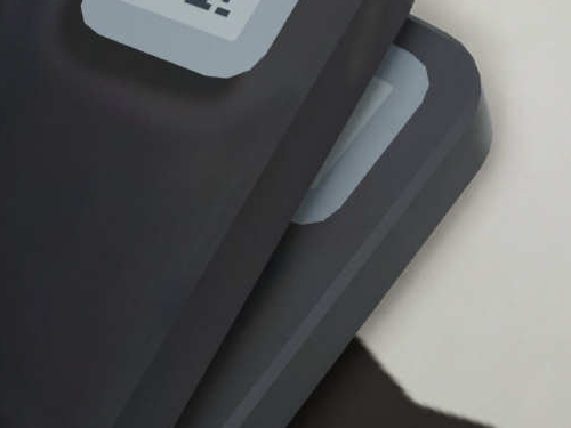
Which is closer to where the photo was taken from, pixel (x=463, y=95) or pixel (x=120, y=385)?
Comparing pixel (x=463, y=95) and pixel (x=120, y=385), the smaller distance from the camera belongs to pixel (x=120, y=385).
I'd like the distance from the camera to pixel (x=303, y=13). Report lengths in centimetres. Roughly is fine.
The range from the camera to pixel (x=303, y=13) is 13 centimetres.
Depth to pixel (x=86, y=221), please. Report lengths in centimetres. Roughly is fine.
Pixel (x=86, y=221) has a depth from the camera of 13 centimetres.
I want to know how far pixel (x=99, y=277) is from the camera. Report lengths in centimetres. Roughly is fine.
Measured from the camera, pixel (x=99, y=277) is 12 centimetres away.
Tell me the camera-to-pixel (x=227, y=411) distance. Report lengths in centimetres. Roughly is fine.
From where the picture was taken, pixel (x=227, y=411) is about 14 centimetres away.
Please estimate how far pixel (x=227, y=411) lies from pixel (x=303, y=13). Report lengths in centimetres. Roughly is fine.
Measured point to point, pixel (x=227, y=411) and pixel (x=303, y=13) are 5 centimetres apart.
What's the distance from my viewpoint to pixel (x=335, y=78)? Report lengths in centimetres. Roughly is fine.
From where the picture was taken, pixel (x=335, y=78) is about 13 centimetres away.
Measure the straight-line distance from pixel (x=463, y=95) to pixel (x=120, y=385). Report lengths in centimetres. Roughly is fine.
A string stretched from pixel (x=463, y=95) to pixel (x=120, y=385) would measure 7 centimetres.
